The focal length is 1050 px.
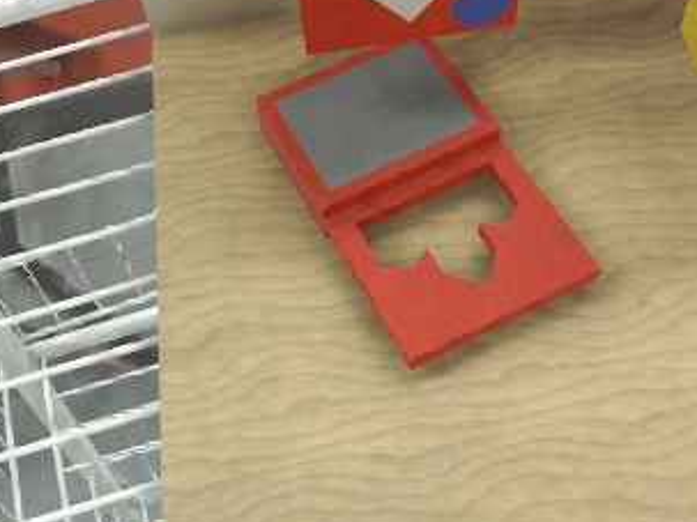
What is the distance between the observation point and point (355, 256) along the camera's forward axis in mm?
322

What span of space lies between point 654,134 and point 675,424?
0.10m

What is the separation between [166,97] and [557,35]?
143 mm

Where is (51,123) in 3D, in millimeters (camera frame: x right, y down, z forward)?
(-458, -213, 1586)

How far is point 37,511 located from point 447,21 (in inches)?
43.25

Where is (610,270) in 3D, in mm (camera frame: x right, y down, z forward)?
(80, 3, 327)

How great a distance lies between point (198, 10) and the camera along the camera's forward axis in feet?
1.27

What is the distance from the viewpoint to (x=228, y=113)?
1.217 feet

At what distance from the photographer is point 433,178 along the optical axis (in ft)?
1.10

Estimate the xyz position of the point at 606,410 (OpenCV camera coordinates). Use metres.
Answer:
(0.073, 0.042, 0.303)

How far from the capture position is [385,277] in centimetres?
31.7

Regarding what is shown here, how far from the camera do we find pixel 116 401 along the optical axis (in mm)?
1333

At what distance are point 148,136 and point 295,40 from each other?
3.967ft

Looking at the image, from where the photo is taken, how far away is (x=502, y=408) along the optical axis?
30.6cm

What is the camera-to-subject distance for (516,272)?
0.32m

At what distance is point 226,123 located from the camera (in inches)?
14.51

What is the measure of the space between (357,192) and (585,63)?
103 mm

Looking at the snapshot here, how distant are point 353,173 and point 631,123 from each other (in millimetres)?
98
